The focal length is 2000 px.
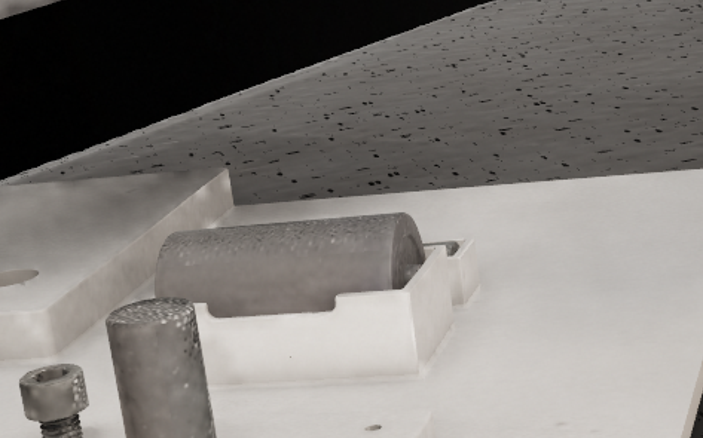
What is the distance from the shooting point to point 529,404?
0.422 meters

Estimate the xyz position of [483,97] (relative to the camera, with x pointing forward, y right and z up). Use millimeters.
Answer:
(806, 53, 49)

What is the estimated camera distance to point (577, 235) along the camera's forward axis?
551mm

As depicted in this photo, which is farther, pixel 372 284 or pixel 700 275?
pixel 700 275

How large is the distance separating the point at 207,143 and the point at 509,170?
0.161 m

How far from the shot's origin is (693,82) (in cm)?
77.5

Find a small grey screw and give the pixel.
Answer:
(60, 431)

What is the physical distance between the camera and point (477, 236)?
56.5 cm

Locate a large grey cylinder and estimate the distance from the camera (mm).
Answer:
(219, 266), 464 mm

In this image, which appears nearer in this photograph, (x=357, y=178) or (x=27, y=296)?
(x=27, y=296)

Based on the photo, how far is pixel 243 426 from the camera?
1.337 ft

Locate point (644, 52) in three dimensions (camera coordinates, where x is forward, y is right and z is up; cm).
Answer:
(85.5, 12.5, 7.1)

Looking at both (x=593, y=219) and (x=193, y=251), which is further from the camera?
(x=593, y=219)

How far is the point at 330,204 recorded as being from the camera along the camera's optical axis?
2.069 ft

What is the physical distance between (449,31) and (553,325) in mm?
525

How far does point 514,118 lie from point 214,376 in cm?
31.7

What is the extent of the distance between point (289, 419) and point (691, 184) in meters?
0.218

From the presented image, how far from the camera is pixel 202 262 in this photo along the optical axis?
46.6cm

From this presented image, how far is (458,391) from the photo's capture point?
1.435 feet
